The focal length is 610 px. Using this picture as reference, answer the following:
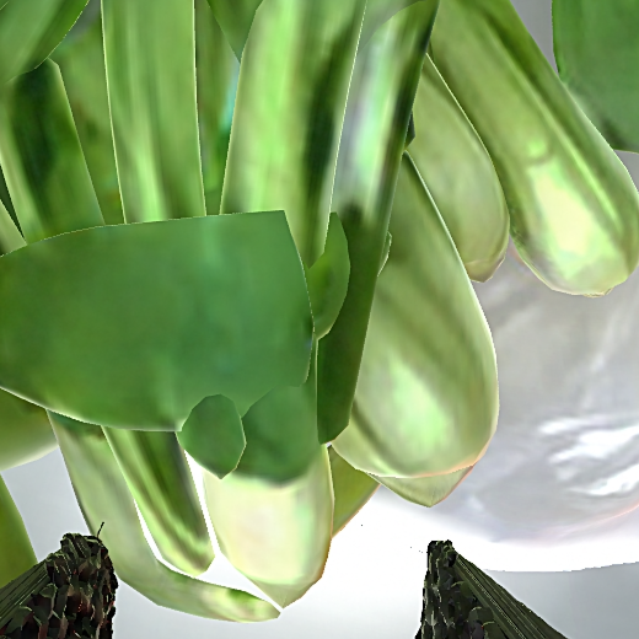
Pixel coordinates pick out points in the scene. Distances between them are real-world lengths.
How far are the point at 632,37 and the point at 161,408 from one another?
0.146 m

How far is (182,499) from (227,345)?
3.0 cm

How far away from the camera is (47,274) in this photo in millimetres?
71

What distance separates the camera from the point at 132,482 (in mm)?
93

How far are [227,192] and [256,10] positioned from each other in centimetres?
2.6

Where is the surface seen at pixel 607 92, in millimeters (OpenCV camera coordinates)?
(79, -64, 148)

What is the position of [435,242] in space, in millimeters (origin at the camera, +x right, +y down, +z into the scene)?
(22, -15, 115)

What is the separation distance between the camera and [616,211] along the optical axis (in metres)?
0.151

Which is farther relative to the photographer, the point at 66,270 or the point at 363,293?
the point at 363,293

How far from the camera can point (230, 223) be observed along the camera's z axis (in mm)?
78

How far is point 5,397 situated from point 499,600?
0.271ft

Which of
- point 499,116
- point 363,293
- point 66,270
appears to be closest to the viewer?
point 66,270

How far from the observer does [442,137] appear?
14.4 centimetres

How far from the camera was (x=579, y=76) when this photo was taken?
0.149 meters

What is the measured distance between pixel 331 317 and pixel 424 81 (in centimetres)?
7.9

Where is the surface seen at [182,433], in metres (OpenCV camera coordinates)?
(-0.020, 0.016, 0.086)

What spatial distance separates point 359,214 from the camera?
89mm

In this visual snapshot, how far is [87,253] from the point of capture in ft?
0.236

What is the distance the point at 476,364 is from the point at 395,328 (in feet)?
0.064

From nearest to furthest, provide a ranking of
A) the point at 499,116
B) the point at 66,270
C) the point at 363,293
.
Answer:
the point at 66,270
the point at 363,293
the point at 499,116

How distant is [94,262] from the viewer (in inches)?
2.84

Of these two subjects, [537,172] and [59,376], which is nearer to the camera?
[59,376]
